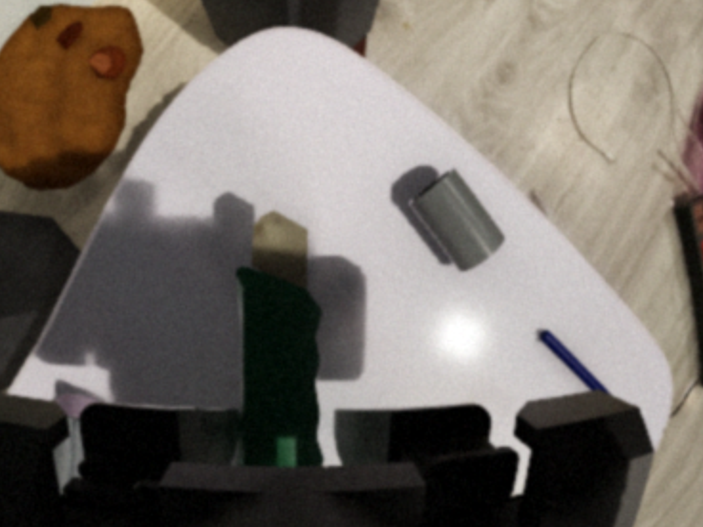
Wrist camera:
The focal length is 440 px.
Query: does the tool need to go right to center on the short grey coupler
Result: yes
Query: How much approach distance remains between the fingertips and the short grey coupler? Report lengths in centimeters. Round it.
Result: 3
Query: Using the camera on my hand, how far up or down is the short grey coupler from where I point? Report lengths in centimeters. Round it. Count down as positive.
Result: -8
